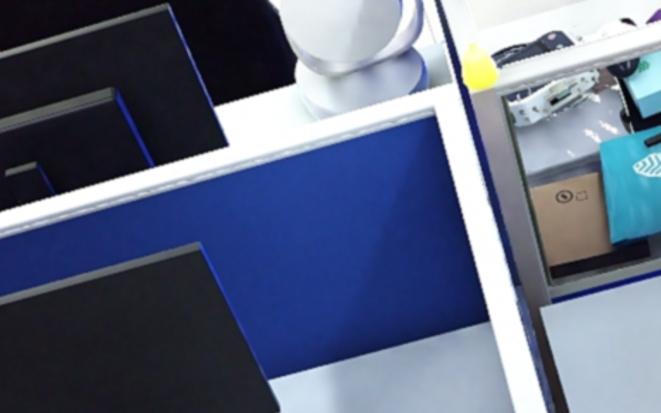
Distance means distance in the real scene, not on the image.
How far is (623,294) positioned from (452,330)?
9.98 inches

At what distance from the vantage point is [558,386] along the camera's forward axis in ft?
7.941

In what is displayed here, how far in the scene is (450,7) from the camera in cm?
208.0

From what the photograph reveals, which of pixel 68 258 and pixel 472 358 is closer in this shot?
pixel 68 258

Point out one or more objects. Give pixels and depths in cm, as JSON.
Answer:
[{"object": "white fan", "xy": [330, 28], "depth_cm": 250.3}, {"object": "teal packet", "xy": [641, 167], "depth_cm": 230.9}]

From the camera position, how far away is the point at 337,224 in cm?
209.9

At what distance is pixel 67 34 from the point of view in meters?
2.074

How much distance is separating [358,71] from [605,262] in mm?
595

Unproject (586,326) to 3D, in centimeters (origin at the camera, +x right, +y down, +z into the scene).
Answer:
(36.8, 17.2, 223.3)

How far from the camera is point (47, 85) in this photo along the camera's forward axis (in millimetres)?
2120

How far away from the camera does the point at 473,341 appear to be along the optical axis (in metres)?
2.267

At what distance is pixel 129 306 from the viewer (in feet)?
6.127

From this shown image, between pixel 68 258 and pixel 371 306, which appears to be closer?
pixel 68 258

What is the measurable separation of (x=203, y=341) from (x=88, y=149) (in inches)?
15.52

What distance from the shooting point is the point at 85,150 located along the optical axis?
7.147 feet

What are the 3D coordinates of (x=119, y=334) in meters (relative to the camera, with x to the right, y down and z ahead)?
(-0.258, 0.157, 1.902)

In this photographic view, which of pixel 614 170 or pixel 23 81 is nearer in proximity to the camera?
pixel 23 81

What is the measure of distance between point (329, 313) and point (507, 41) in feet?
2.290
